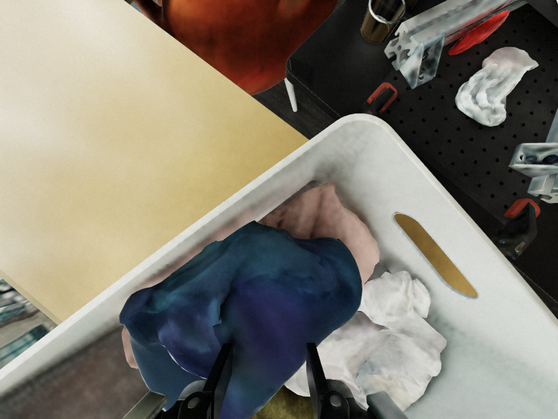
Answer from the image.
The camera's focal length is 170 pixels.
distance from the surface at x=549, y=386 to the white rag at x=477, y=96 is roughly 13 in
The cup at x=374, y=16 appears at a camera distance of 10 in.
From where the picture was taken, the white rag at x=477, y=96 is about 10 in away.
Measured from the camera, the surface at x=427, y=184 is 5 in away.
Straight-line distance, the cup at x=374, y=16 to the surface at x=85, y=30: 19 in.
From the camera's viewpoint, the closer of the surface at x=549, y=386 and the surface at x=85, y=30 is the surface at x=549, y=386.
